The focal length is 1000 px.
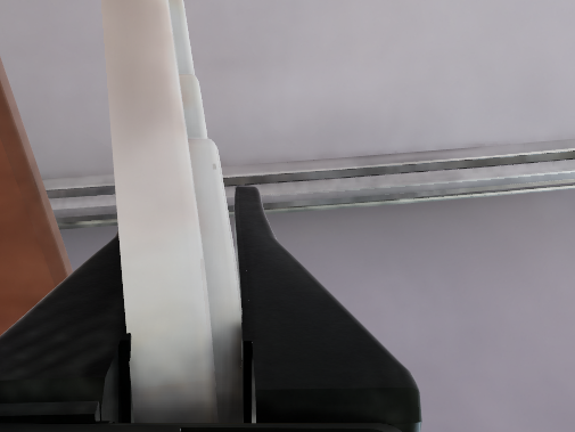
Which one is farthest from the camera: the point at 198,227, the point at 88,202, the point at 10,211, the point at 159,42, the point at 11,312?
the point at 88,202

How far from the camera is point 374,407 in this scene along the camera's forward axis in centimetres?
13.4

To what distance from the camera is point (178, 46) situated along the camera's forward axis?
208 millimetres

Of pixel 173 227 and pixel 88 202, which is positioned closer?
pixel 173 227

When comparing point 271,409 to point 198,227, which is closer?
point 271,409

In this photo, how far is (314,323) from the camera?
0.495 feet

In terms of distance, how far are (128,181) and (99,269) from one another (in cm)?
1.7

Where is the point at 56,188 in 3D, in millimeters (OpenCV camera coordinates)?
(-168, -20, 720)

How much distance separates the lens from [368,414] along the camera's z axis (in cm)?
13.4

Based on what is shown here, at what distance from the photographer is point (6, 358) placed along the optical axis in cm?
13.9

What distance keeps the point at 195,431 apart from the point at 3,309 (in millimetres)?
341

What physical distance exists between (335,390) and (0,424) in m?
0.044

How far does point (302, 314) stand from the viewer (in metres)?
0.153

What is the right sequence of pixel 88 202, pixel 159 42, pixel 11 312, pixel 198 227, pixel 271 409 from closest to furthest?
pixel 271 409 < pixel 198 227 < pixel 159 42 < pixel 11 312 < pixel 88 202

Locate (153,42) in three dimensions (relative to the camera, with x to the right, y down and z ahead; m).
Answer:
(-0.024, -0.031, 0.177)

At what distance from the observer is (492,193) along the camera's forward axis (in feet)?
2.412

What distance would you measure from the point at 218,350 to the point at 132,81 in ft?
0.164

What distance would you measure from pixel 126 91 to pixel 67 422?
0.203 feet

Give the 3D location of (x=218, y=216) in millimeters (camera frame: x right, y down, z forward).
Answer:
(-11, 0, 159)

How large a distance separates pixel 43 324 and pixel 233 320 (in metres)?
0.028

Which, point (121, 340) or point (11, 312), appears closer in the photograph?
point (121, 340)

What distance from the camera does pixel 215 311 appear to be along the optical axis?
151 mm

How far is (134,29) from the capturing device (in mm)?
178
